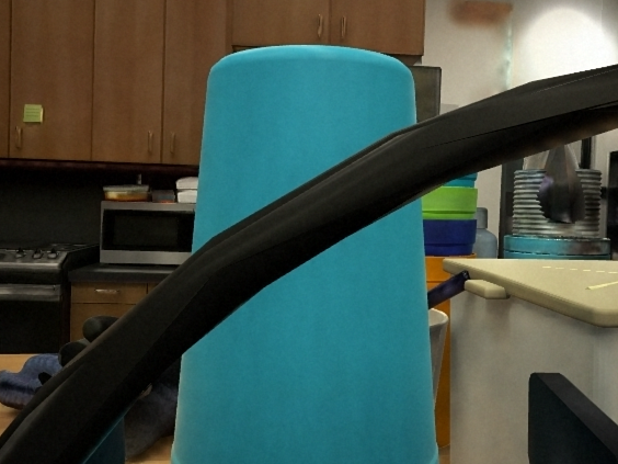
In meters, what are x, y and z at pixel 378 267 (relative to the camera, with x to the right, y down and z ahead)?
(0.016, 0.008, 0.133)

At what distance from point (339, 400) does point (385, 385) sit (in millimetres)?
12

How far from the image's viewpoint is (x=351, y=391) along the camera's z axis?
129 millimetres

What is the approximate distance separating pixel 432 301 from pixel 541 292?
0.292 feet

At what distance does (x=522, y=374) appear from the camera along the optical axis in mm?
244

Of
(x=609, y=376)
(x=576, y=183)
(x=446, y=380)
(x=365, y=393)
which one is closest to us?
(x=365, y=393)

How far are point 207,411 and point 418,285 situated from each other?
5.8 cm

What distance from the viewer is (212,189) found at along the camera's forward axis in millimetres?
140

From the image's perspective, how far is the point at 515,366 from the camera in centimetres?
25.1

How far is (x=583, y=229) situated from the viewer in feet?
1.722

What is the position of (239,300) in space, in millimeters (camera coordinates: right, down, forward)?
(-5, 5, 42)

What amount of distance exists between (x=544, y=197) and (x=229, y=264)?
53.4 cm

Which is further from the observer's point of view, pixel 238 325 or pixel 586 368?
pixel 586 368

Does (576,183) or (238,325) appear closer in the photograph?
(238,325)

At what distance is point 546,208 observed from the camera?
52.7cm

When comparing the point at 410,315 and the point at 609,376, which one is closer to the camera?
the point at 410,315

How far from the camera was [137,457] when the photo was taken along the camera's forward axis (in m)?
0.429

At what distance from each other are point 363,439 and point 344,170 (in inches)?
3.92

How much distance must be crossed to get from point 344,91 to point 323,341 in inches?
2.18

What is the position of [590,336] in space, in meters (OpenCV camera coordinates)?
(0.094, 0.035, 0.194)

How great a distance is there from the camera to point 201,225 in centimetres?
14.4

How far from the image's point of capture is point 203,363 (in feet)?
0.453

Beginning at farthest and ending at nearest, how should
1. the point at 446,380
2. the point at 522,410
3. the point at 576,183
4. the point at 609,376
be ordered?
the point at 576,183, the point at 446,380, the point at 522,410, the point at 609,376
